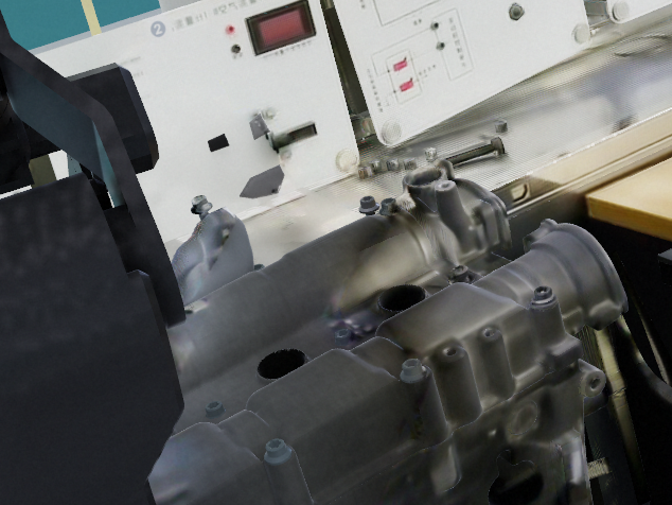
the depth at point x=494, y=399 (meters)?

Approximately 0.627 m.

Where along the depth axis is the long bolt seen at x=463, y=157, counting from the camera (meters)?

Approximately 1.299 m.

Out of point x=345, y=351 and point x=623, y=323, which is closer in?

Point x=345, y=351.

Between point x=365, y=202 and the long bolt seen at x=463, y=157, what's the distance (meters)?

Approximately 0.573 m.

